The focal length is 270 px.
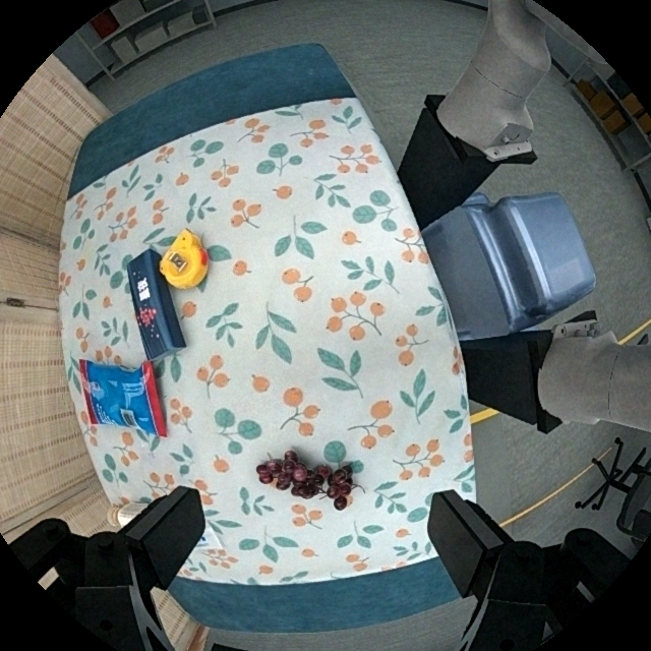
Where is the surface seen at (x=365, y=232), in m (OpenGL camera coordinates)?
(0.058, 0.134, -0.365)

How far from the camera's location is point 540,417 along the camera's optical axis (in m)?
0.337

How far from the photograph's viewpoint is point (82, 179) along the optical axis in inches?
15.05

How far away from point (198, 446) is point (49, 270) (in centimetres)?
69.8

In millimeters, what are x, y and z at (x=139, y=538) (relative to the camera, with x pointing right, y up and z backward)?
(-48, -56, -41)

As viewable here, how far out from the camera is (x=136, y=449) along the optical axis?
349 millimetres

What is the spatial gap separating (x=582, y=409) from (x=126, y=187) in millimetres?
879

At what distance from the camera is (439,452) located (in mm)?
346

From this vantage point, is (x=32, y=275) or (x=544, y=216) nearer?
(x=544, y=216)

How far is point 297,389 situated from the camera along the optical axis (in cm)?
35.6

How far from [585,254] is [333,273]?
50.7cm

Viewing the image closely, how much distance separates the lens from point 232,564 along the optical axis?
0.335 meters

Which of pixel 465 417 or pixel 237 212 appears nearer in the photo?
pixel 465 417

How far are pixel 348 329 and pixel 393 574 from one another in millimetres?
474

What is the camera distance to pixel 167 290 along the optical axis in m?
0.351

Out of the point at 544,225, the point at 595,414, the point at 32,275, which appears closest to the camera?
the point at 595,414

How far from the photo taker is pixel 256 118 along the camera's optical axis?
0.382 metres
